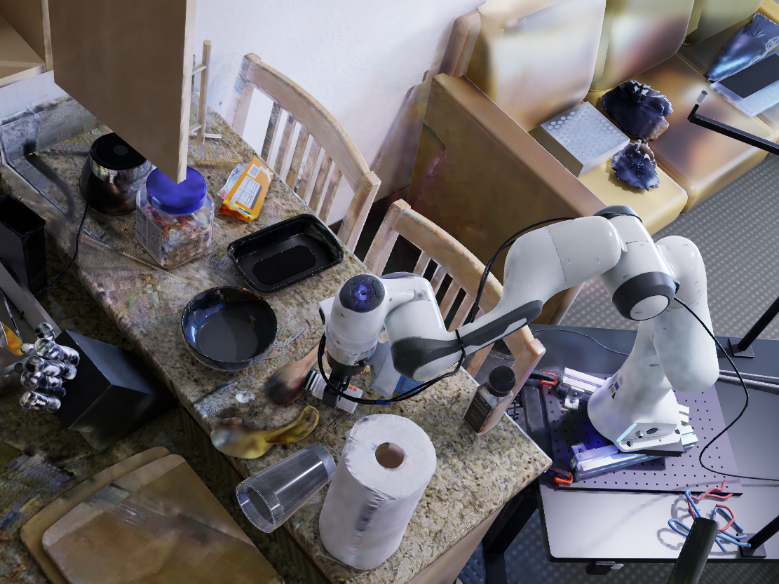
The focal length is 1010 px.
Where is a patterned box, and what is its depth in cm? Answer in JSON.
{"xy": [592, 131], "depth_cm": 328.8}
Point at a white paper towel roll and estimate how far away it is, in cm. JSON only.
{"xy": [374, 516], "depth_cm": 159.1}
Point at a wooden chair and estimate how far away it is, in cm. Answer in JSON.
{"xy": [461, 273], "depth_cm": 215.8}
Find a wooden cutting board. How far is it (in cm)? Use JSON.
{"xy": [163, 520], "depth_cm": 181.1}
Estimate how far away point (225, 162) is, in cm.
223.2
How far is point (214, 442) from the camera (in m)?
1.824
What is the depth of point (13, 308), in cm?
201.9
